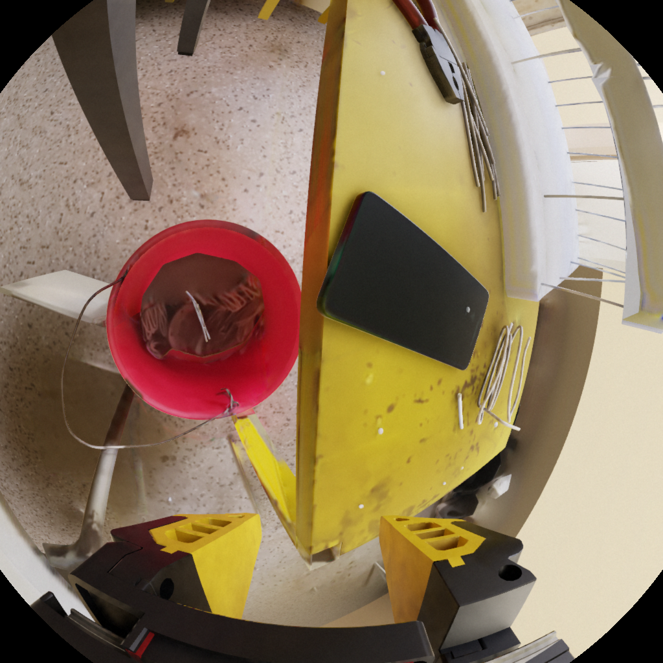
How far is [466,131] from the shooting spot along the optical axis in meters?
0.171

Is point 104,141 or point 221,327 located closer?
point 104,141

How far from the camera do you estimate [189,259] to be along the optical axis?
39.8 centimetres

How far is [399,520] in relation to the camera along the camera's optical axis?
9.4 cm

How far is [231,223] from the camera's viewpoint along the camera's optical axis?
0.323 metres

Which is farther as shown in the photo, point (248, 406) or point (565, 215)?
point (248, 406)

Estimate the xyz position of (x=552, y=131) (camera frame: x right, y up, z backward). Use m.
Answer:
(0.281, 0.253, -0.212)

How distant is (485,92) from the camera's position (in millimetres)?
166

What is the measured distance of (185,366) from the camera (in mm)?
471

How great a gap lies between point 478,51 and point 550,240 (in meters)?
0.205

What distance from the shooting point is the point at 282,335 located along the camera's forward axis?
0.437 m

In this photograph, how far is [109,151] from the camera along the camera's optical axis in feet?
0.682

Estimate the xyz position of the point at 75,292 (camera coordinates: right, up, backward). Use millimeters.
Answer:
(-384, 59, -296)

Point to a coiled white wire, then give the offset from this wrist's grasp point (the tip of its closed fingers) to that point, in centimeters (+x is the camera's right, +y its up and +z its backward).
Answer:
(492, 401), offset (14.9, 2.4, -11.5)

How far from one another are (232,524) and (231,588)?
0.081 ft

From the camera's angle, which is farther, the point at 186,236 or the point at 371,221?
the point at 186,236

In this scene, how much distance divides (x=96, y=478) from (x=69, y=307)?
8.22 inches

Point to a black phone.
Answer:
(444,304)

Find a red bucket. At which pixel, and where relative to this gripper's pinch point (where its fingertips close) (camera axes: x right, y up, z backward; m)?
[240, 391], offset (-0.135, -0.006, -0.308)
